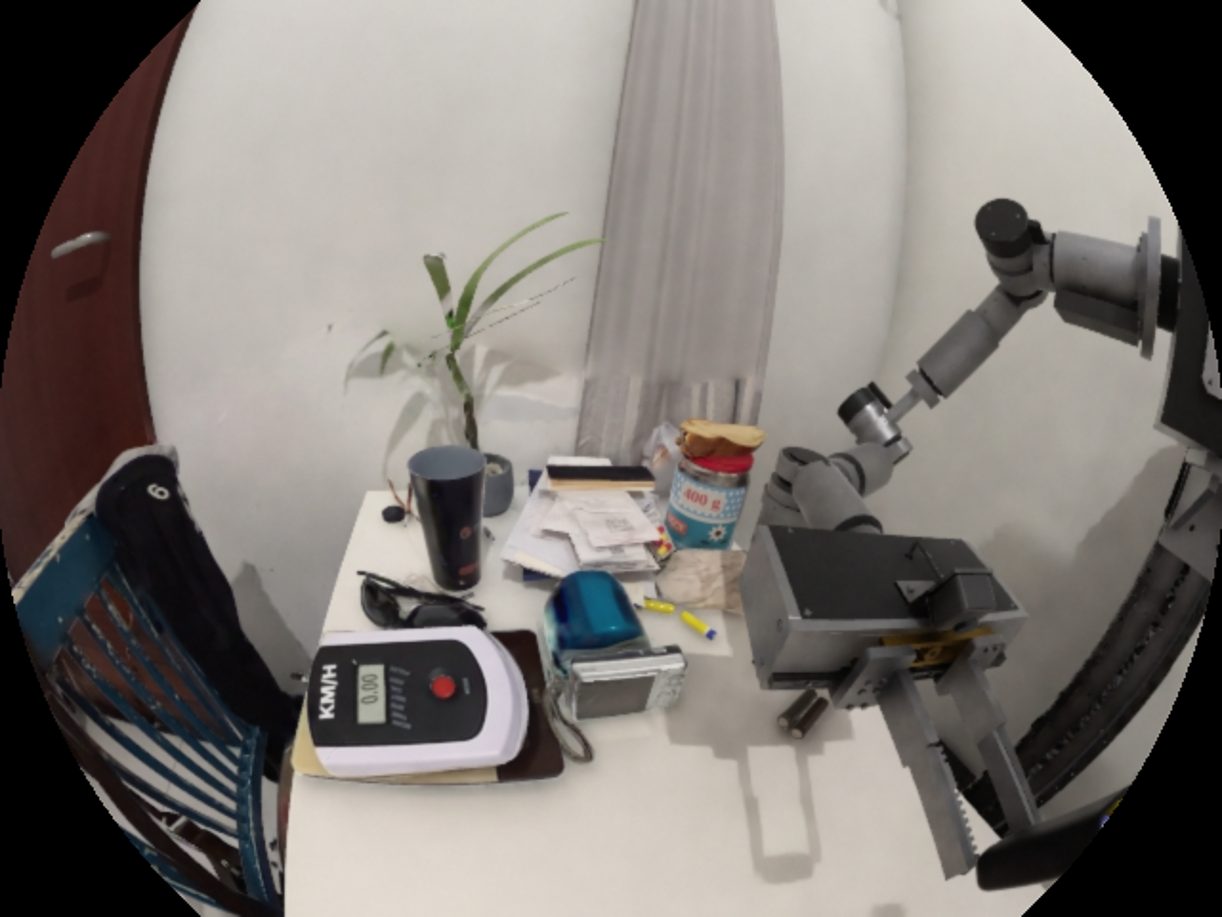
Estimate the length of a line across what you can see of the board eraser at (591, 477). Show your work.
Actual size ~ 14.0 cm
Edge pixels: (546, 477), (654, 477)
Apparent size = 654 - 546 = 108 px
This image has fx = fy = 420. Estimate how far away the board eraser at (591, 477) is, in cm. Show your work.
Depth = focal length * actual size / apparent size = 420 * 14.0 / 108 = 54.4 cm
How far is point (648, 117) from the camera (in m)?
0.467
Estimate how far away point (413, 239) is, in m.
0.482
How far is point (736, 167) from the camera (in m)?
0.470
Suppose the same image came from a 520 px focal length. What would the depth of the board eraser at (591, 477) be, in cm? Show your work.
Depth = focal length * actual size / apparent size = 520 * 14.0 / 108 = 67.4 cm
